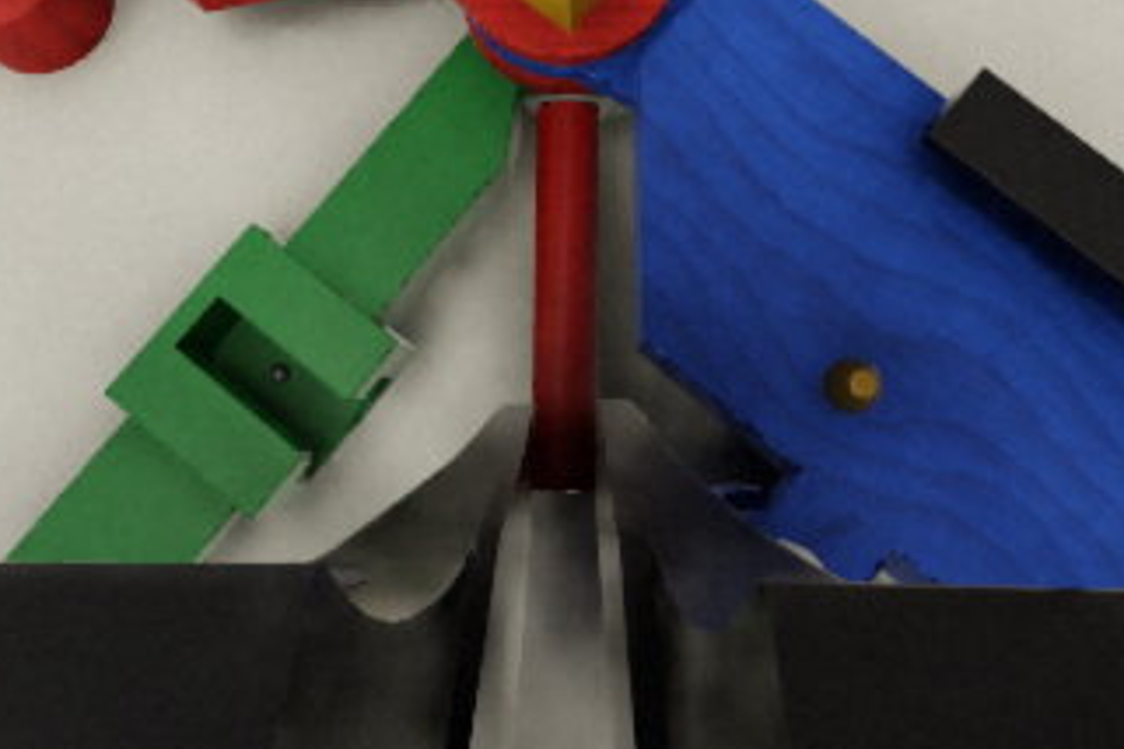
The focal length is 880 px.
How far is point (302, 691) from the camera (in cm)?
3.3
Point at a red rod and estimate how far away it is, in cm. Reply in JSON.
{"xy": [558, 400], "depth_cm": 14.5}
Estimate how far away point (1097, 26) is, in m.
0.169
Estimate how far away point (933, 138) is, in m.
0.119
